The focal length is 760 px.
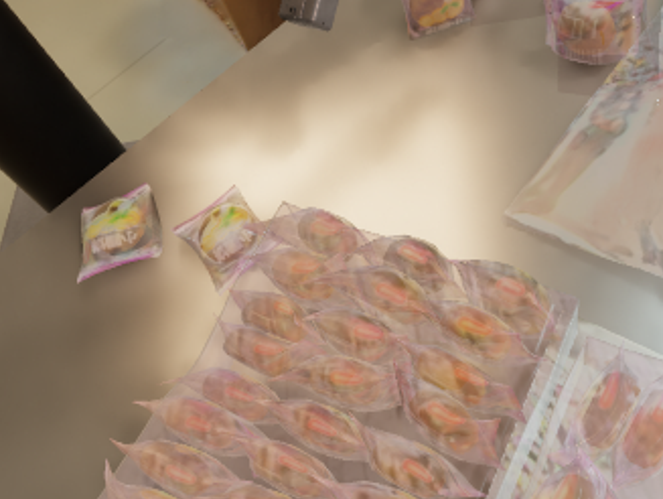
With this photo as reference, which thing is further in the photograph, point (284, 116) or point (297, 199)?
point (284, 116)

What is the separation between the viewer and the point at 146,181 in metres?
0.764

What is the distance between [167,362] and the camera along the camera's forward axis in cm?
65.0

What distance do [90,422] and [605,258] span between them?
0.441m

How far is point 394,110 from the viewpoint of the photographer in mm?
724

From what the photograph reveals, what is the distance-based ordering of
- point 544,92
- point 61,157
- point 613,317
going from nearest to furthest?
point 613,317 < point 544,92 < point 61,157

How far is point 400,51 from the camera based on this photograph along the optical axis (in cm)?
76.1

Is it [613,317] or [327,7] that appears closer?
[613,317]

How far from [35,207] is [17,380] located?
2.203 ft

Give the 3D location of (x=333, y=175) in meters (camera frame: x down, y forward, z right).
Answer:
(-0.068, 0.704, 0.003)

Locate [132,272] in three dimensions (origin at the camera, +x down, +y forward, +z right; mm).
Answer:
(22, 710, -181)

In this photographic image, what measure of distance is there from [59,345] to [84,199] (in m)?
0.159

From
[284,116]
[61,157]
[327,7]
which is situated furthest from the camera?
[61,157]

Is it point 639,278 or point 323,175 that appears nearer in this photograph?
point 639,278

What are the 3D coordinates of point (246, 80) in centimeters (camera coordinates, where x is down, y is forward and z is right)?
(-17.5, 80.0, -8.7)

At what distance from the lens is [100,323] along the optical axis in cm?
69.1

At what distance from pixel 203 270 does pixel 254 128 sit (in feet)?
0.528

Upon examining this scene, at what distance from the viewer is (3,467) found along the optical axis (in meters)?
0.642

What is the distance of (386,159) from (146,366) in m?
0.278

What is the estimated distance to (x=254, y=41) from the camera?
1.669 metres

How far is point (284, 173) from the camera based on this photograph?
0.721 metres

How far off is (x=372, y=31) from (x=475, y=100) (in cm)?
15.1

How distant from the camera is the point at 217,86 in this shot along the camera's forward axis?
0.807 metres
